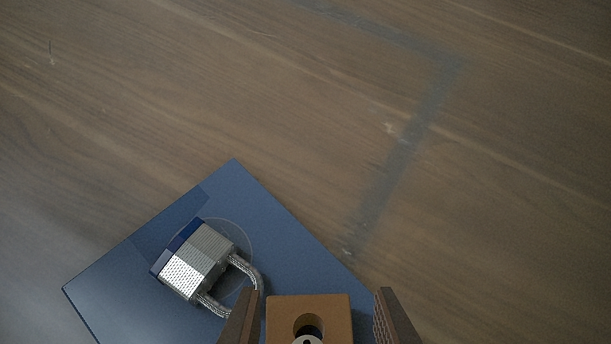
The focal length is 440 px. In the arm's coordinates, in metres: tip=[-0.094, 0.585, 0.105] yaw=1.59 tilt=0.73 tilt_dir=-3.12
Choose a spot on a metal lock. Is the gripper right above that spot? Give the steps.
Metal lock: at (193, 248)
Where the gripper would land: (313, 336)
Error right in the picture: about -0.083 m
Error up in the picture: about 0.060 m
Picture right, in the arm's axes = (cos(yaw), sin(yaw)) = (cos(1.59), sin(1.59)) = (-0.019, 1.000)
Picture up, in the arm's axes = (-sin(yaw), cos(yaw)) = (-1.000, -0.019)
Move = error right * picture right + error up * picture up = -0.083 * (-0.019, 1.000) + 0.060 * (-1.000, -0.019) = (-0.058, -0.084) m
New position = tip + move = (-0.094, 0.585) + (-0.058, -0.084) = (-0.152, 0.501) m
Distance to move = sqrt((-0.058)^2 + (-0.084)^2) = 0.102 m
Lined up (within 0.02 m)? 0.102 >= 0.02, so no
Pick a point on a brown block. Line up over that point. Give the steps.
Brown block: at (329, 323)
Where the gripper would land: (313, 336)
Error right in the picture: about 0.009 m
Error up in the picture: about 0.008 m
Picture right, in the arm's axes = (cos(yaw), sin(yaw)) = (cos(1.59), sin(1.59)) = (-0.019, 1.000)
Picture up, in the arm's axes = (-sin(yaw), cos(yaw)) = (-1.000, -0.019)
Move = error right * picture right + error up * picture up = 0.009 * (-0.019, 1.000) + 0.008 * (-1.000, -0.019) = (-0.008, 0.009) m
New position = tip + move = (-0.094, 0.585) + (-0.008, 0.009) = (-0.102, 0.594) m
Distance to move = sqrt((-0.008)^2 + 0.009^2) = 0.012 m
Lined up already (within 0.02 m)? 0.012 < 0.02, so yes
